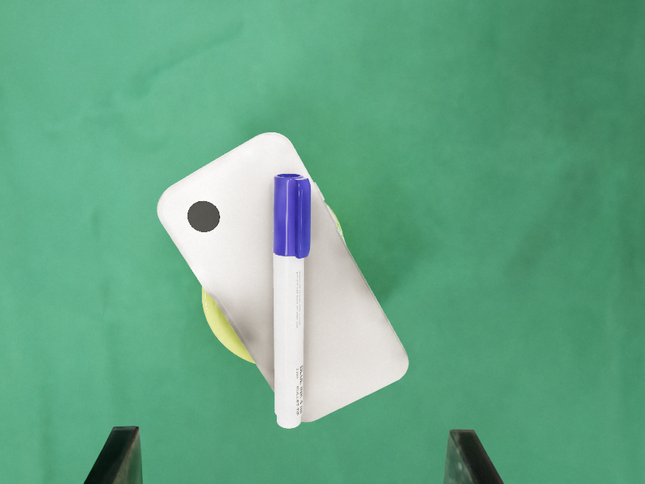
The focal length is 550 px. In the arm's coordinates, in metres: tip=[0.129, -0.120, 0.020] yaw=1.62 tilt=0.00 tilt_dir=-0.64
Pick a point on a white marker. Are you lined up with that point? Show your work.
White marker: pixel (292, 322)
Where the gripper would land: (289, 302)
Offset right in the picture ≈ 0.002 m
Offset up in the picture ≈ -0.010 m
Picture right, in the arm's axes = (cos(yaw), sin(yaw)) = (cos(1.62), sin(1.62)) = (-0.049, 0.999)
Picture up, in the arm's axes = (-sin(yaw), cos(yaw)) = (-0.999, -0.049)
Move = offset right × picture right + offset up × picture up = 0.002 × (-0.049, 0.999) + (-0.010) × (-0.999, -0.049) = (0.010, 0.002) m
Target = tip + move = (0.129, -0.120) + (0.010, 0.002) = (0.139, -0.118) m
Length of the move = √(0.010² + 0.002²) = 0.010 m
Lined up (within 0.02 m)? 0.010 < 0.02, so yes
